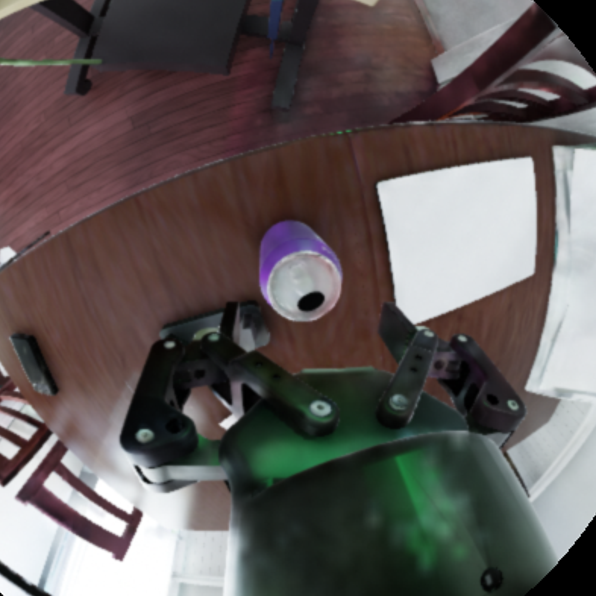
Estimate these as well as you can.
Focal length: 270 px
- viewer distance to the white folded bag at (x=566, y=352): 0.401 m
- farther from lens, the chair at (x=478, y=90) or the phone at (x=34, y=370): the phone
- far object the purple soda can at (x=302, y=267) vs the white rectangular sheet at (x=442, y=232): the white rectangular sheet
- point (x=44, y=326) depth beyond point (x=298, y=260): 0.113 m
